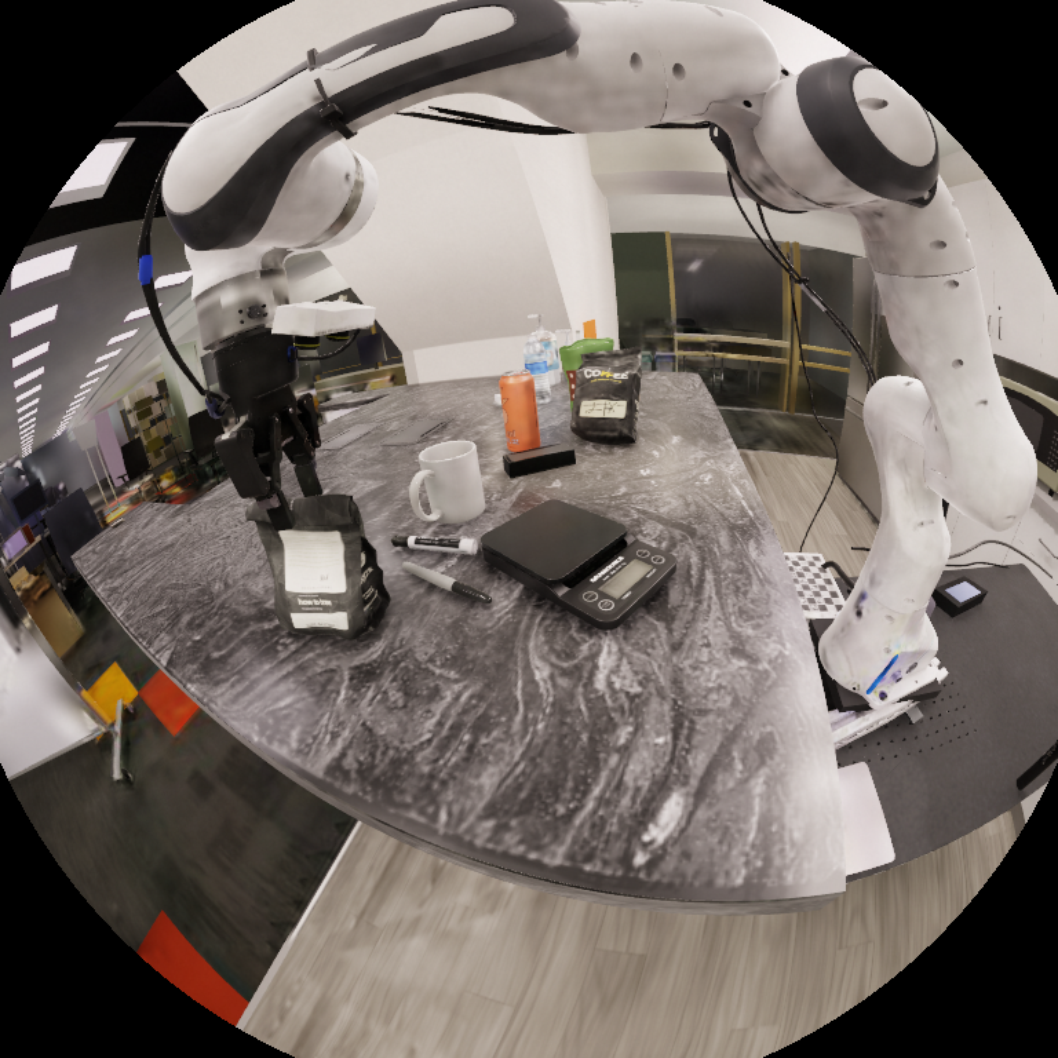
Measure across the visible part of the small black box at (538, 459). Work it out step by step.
Actual size ≈ 12.4 cm
Edges: (504, 467), (574, 451)
Size in the image = sqrt((574 - 504)^2 + (467 - 451)^2) = 72 px
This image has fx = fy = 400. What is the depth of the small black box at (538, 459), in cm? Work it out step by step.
Depth = focal length * actual size / size in the image = 400 * 12.4 / 72 = 68.9 cm
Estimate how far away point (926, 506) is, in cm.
29.5
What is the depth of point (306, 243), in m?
0.207
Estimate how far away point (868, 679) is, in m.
0.361
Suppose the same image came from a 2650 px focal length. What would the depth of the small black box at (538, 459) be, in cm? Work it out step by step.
Depth = focal length * actual size / size in the image = 2650 * 12.4 / 72 = 456.4 cm
